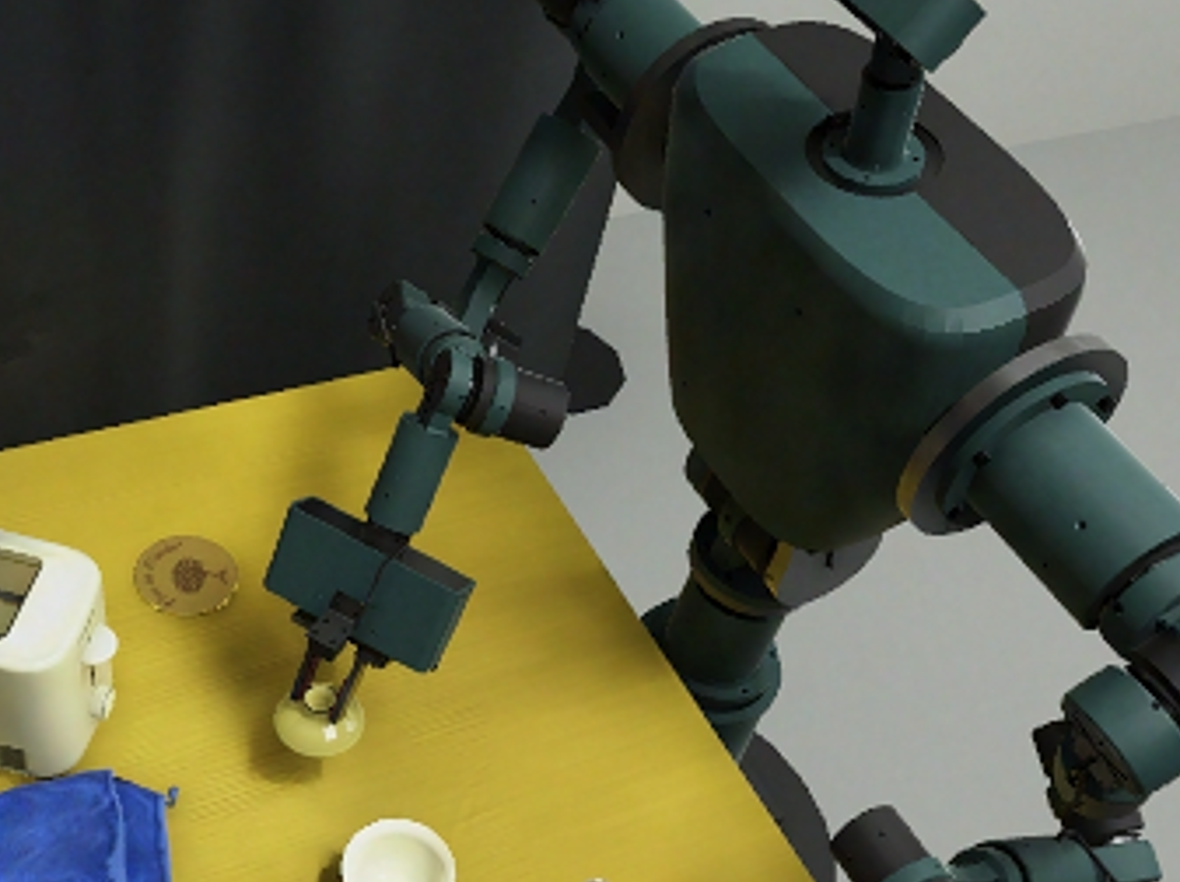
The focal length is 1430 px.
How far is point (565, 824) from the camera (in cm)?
124.0
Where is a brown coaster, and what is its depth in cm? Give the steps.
Pixel: (204, 565)
Edge pixels: (133, 575), (238, 575)
Apparent size = 238 - 133 = 105 px
True size ≈ 9.7 cm
Depth = focal length × true size / apparent size = 1430 × 9.7 / 105 = 132.1 cm
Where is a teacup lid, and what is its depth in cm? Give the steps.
Pixel: (292, 722)
Edge pixels: (273, 719), (364, 719)
Apparent size = 364 - 273 = 91 px
True size ≈ 7.4 cm
Depth = focal length × true size / apparent size = 1430 × 7.4 / 91 = 116.3 cm
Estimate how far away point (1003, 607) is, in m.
2.510
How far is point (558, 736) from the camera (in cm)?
129.7
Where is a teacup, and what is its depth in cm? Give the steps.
Pixel: (383, 869)
Edge pixels: (344, 873), (455, 873)
Apparent size = 455 - 344 = 111 px
True size ≈ 8.8 cm
Depth = focal length × true size / apparent size = 1430 × 8.8 / 111 = 113.4 cm
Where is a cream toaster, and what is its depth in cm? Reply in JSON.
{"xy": [29, 698], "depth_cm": 109.8}
